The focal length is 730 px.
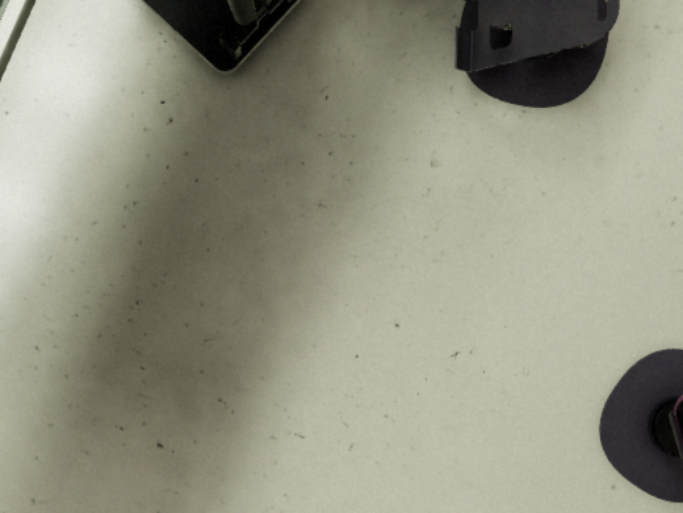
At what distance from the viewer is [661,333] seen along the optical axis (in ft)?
1.469

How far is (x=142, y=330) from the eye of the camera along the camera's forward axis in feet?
1.340

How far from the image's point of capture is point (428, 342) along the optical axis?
16.94 inches

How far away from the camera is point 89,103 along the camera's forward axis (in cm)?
40.4

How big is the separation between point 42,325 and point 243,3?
21.0 cm

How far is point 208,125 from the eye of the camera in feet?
1.355

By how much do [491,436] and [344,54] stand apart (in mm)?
234

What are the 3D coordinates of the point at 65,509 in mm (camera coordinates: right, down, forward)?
(-161, 147, 403)

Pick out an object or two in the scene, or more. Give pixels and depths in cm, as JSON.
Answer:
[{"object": "black folding phone stand", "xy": [220, 0], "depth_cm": 40.5}, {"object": "round dark phone stand", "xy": [642, 397], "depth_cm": 44.4}]

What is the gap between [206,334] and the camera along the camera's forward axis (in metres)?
0.413

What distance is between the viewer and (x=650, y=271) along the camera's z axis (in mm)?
447

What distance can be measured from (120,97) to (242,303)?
137mm

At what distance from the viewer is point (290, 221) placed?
16.52 inches

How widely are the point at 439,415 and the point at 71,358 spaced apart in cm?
21.4

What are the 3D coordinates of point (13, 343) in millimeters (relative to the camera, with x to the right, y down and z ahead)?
(-190, 51, 399)

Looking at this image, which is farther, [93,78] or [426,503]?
[426,503]
